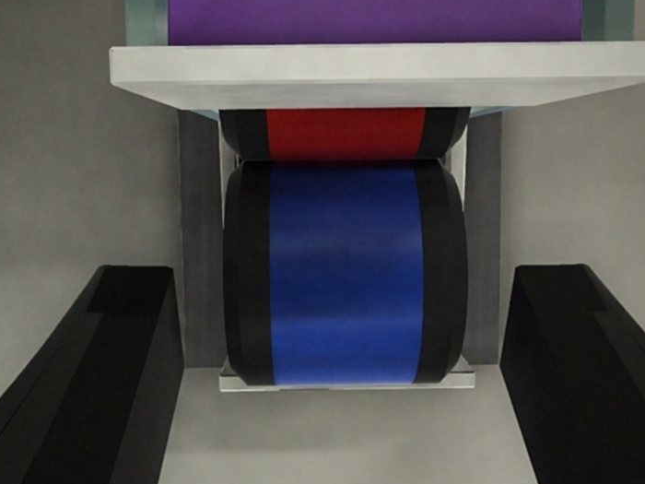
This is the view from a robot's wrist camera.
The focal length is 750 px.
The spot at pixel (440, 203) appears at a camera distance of 11.1 cm.
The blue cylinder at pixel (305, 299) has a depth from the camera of 10.8 cm.
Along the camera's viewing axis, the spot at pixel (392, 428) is 16.5 cm out.
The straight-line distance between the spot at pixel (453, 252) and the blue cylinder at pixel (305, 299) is 2.2 cm.
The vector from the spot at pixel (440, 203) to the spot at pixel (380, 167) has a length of 1.2 cm.
